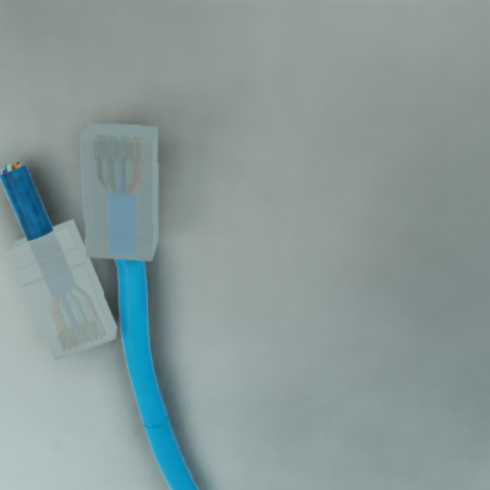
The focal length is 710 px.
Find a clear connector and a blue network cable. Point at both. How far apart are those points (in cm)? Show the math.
Clear connector: pixel (121, 157), depth ≈ 11.4 cm
Blue network cable: pixel (159, 425), depth ≈ 13.3 cm
Gap across the image ≈ 4.8 cm
Depth gap = 13.3 - 11.4 = 1.9 cm
Straight-line distance = √(gap across the image² + depth gap²) = √(4.8² + 1.9²) = 5.2 cm
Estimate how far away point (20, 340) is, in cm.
13.4
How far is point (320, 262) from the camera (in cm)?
13.2
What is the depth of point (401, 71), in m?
0.124
